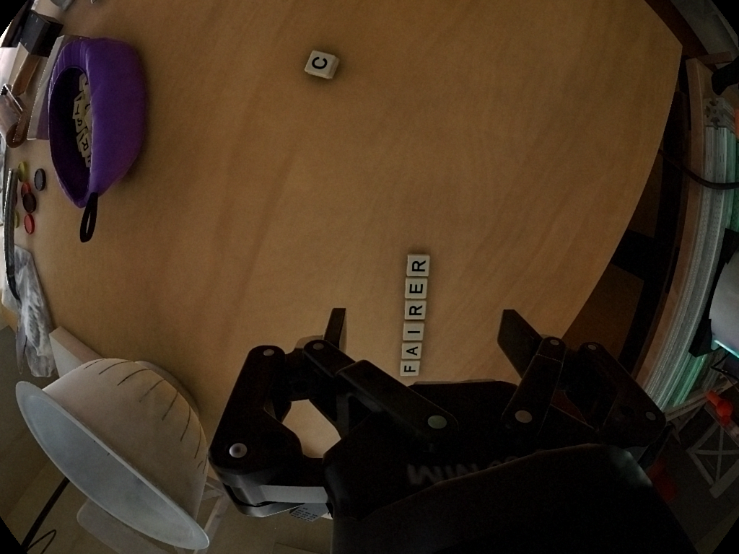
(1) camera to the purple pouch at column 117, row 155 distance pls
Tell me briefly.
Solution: About 0.183 m.
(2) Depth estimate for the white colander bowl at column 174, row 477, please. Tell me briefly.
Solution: About 0.191 m from the camera.
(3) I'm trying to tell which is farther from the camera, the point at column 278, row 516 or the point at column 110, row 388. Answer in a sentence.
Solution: The point at column 278, row 516 is the farther one.
